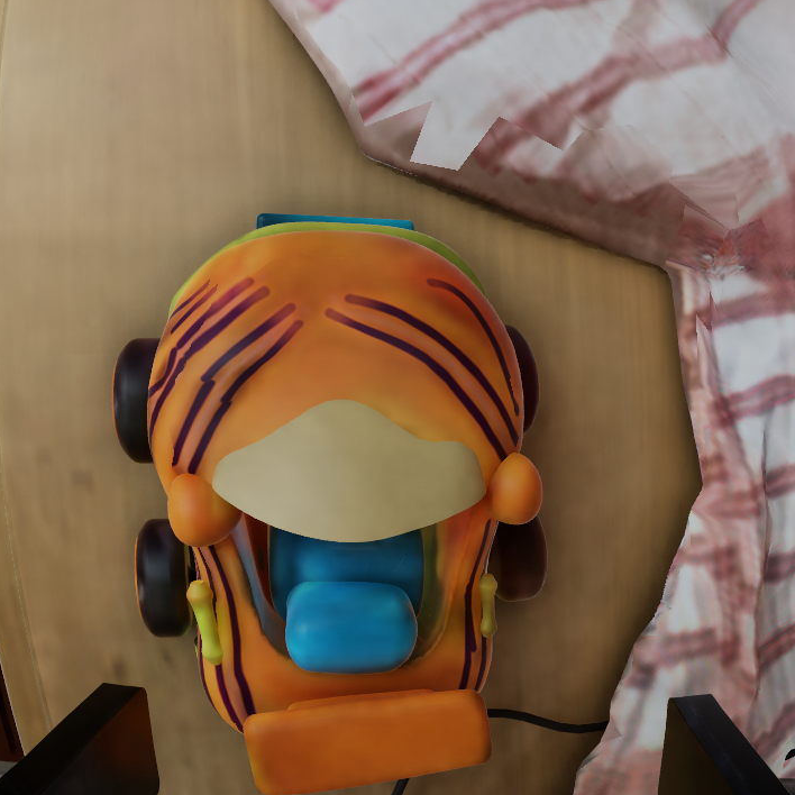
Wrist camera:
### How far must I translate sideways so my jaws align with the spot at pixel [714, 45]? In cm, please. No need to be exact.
Should be 8 cm to the right.

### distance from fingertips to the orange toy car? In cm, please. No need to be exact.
That's about 4 cm.

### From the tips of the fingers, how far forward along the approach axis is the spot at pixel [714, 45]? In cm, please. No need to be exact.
Still 6 cm.

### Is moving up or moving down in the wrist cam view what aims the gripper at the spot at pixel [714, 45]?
Up, in the camera frame.

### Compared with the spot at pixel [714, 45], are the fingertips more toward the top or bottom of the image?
The fingertips are nearer the bottom of the image than the spot at pixel [714, 45].

